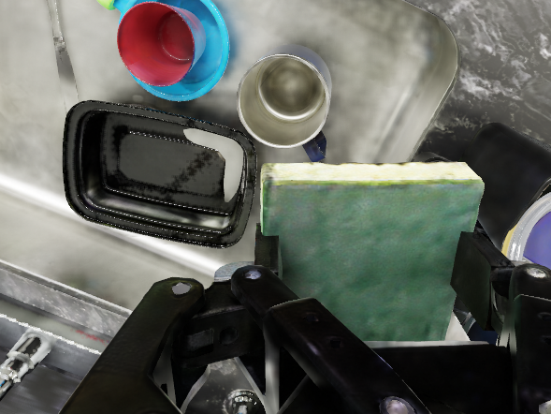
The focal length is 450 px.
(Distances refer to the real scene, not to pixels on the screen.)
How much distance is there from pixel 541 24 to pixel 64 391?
597 millimetres

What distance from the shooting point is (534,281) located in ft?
0.39

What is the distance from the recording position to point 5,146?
1.940ft

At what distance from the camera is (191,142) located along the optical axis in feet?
1.86

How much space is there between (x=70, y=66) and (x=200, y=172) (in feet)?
0.64

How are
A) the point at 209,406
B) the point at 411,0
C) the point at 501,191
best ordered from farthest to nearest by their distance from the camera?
the point at 209,406 → the point at 411,0 → the point at 501,191

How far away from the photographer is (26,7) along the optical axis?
51.8 cm

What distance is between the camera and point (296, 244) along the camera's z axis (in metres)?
0.15

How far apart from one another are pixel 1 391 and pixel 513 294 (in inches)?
18.83

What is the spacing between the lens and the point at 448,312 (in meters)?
0.17

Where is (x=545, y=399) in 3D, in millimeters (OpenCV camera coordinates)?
(44, 32, 74)

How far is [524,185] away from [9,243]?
0.53 metres

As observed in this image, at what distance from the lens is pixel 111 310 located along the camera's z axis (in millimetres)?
502

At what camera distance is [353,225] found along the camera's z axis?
0.15 m

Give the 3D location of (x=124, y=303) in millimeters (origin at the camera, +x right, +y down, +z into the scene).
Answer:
(-174, 111, 526)

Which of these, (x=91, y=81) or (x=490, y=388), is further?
(x=91, y=81)

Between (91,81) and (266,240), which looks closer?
(266,240)

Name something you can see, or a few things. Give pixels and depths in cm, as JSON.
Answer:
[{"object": "utensil", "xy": [67, 90], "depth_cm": 55.3}, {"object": "black container", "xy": [121, 187], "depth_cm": 60.1}, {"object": "red cup", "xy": [164, 60], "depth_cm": 51.0}, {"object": "metal mug", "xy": [289, 107], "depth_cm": 51.7}]
